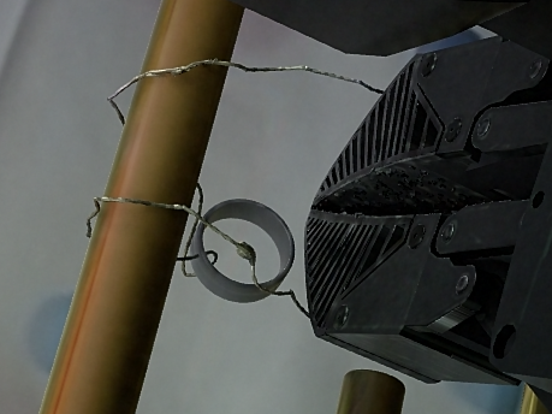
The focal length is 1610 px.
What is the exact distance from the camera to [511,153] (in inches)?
11.07

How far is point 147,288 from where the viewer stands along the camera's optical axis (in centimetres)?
31.4

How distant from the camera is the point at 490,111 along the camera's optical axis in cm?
29.2

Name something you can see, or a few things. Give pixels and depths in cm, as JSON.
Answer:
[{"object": "wooden jewelry holder tray", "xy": [110, 295], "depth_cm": 31.1}, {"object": "silver ring pendant", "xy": [230, 291], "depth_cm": 34.4}]

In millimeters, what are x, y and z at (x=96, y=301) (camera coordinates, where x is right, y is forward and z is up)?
(-35, 311, -18)

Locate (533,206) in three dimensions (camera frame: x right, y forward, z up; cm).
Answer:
(3.8, 23.7, 0.0)

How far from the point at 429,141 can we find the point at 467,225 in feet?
0.112

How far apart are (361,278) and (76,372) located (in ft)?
0.189

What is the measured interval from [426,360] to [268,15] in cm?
15.9

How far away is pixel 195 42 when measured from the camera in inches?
13.24

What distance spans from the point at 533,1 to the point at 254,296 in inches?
8.11

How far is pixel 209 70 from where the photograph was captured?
33.6cm

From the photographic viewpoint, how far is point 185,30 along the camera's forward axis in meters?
0.337

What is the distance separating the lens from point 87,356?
305 millimetres

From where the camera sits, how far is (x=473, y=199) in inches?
12.80

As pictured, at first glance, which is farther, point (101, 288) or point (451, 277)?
point (101, 288)

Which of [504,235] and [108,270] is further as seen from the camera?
[108,270]

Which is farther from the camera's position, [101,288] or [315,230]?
[315,230]
